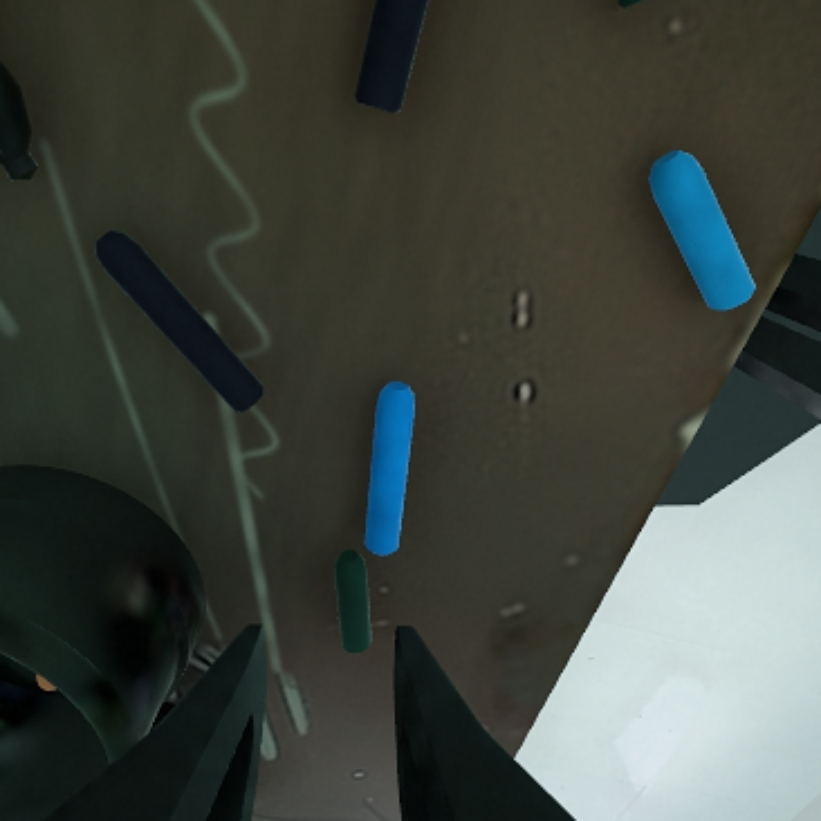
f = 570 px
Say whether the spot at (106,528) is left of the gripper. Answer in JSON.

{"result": true}

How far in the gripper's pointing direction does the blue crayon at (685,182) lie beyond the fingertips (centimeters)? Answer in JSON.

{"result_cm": 0.7}

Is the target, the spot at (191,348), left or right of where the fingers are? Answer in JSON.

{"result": "left"}

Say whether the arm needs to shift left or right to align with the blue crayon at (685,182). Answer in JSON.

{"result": "right"}

